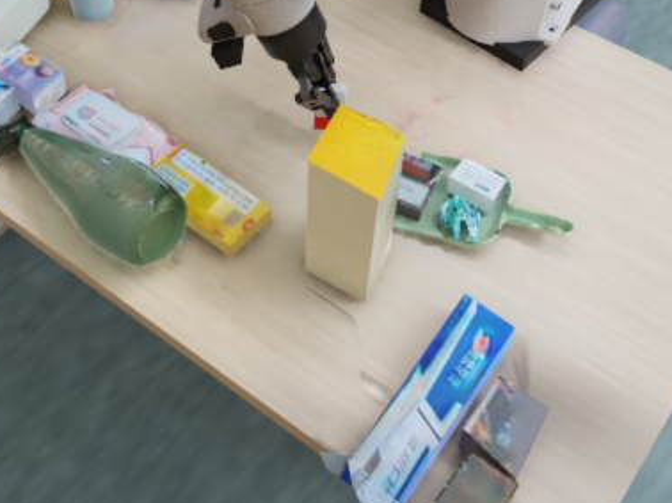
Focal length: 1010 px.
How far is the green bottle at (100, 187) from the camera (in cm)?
109.3
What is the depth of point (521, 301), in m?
1.10
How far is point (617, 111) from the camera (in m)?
1.28
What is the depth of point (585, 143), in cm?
125.0
